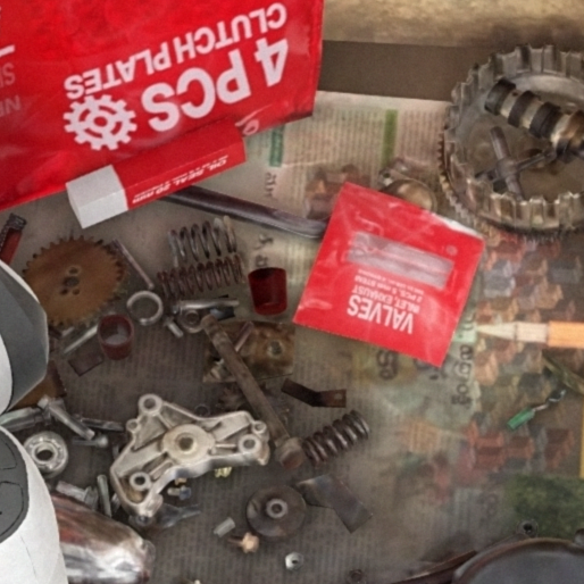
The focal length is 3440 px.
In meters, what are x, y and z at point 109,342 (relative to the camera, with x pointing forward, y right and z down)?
(2.177, -0.115, 0.032)

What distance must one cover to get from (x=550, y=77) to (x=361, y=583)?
0.369 m

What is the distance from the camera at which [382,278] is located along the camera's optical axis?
2177 millimetres

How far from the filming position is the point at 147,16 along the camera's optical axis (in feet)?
6.934

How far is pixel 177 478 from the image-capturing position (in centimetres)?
212.5

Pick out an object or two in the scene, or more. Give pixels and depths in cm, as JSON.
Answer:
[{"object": "large red packet", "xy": [78, 56], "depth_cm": 210.6}]

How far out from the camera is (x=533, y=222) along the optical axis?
2.182 metres

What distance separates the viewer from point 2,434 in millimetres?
1742

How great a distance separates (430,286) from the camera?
2177mm

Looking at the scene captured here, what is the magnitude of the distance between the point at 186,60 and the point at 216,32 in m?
0.026

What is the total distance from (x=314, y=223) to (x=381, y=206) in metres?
0.045

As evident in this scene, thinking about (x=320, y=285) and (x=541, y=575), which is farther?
(x=320, y=285)

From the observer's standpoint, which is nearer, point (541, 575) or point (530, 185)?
point (541, 575)

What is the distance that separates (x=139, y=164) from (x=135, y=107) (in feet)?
0.148

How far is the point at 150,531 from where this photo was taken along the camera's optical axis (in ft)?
6.932

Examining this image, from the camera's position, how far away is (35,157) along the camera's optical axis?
85.36 inches

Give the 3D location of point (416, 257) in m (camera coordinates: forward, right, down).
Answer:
(2.184, 0.079, -0.022)

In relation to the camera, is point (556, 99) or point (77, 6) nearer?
point (77, 6)
